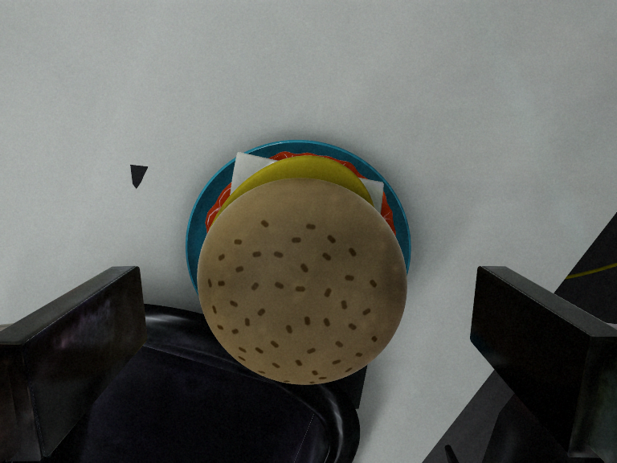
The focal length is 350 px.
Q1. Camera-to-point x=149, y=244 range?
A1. 16.4cm.

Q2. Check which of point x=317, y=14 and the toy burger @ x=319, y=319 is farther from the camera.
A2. Point x=317, y=14.

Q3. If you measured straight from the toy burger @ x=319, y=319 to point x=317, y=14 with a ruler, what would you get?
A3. 12.3cm.

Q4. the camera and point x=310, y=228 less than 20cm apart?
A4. Yes.

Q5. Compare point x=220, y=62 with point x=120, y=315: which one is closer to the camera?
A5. Point x=120, y=315.

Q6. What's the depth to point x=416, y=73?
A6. 15.0cm.

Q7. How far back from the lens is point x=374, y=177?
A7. 14.9cm.

